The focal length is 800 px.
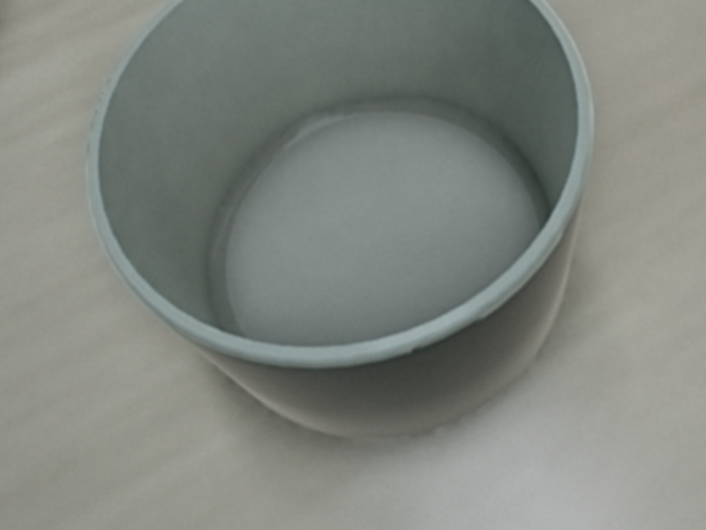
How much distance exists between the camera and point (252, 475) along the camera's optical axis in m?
0.119

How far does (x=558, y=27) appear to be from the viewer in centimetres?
9.1

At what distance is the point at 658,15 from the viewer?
5.41 inches

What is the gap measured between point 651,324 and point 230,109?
71mm

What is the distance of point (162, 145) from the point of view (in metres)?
0.110

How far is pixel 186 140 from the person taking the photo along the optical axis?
0.115 metres

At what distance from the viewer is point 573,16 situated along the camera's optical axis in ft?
0.460

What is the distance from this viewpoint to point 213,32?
0.357 ft

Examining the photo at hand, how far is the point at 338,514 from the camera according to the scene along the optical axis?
0.114 m

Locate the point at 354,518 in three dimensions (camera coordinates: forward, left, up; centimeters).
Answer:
(11.4, -0.1, -3.5)

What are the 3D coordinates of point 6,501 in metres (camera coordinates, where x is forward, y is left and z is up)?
(0.124, 0.048, -0.033)
